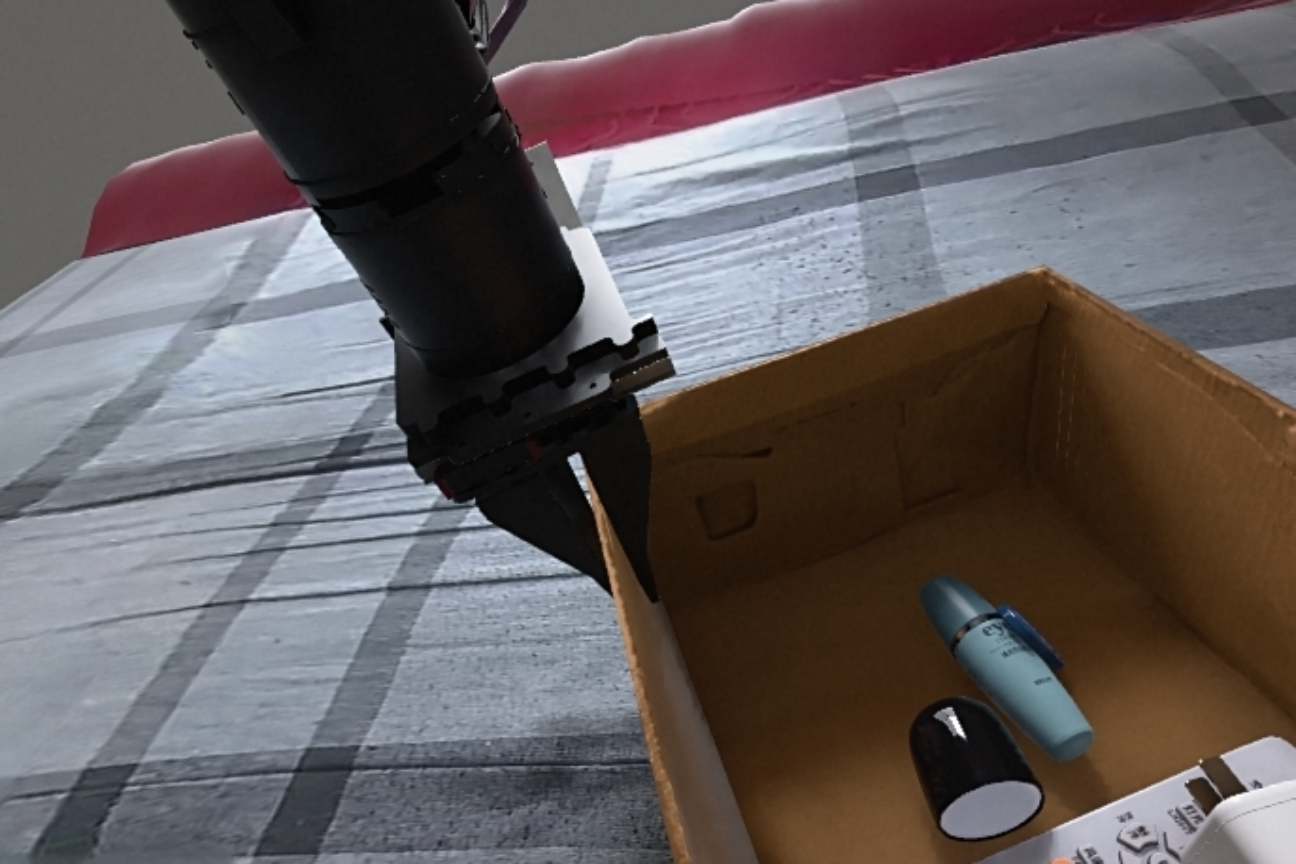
1. The black round cap at column 961, row 791: how wide? In centimeters, please.
approximately 3.5 centimeters
2. Need to know how long the black round cap at column 961, row 791 is before moving on. In centimeters, please.
approximately 5.0 centimeters
3. Grasp planning: width of the light blue cosmetic bottle at column 1072, row 732? In centimeters, please.
approximately 2.3 centimeters
